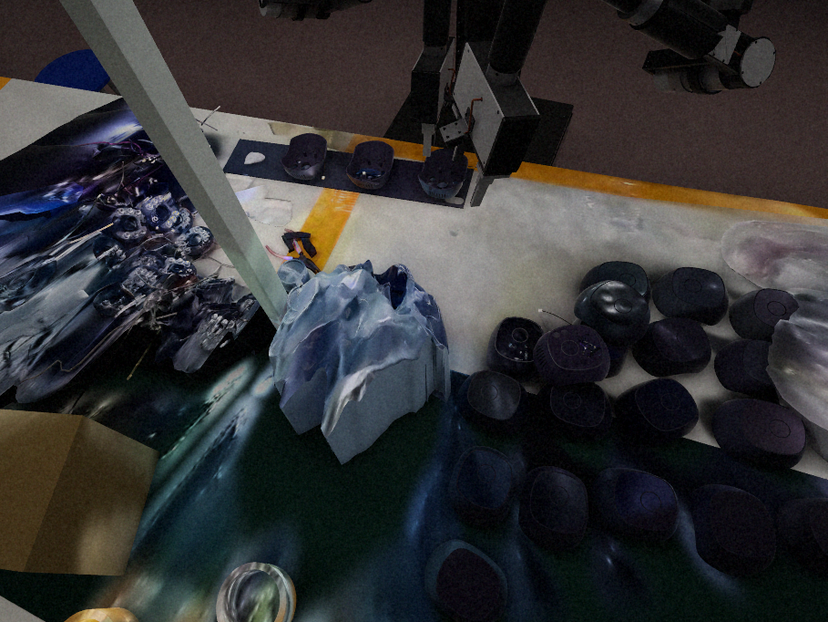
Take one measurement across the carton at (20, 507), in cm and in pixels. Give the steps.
Real size ≈ 18.1 cm
Edges: (16, 570), (28, 411)
Size in pixels = √((28 - 16)² + (570 - 411)²) = 159 px
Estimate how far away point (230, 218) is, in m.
0.593
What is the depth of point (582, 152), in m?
1.933
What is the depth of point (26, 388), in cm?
86.8
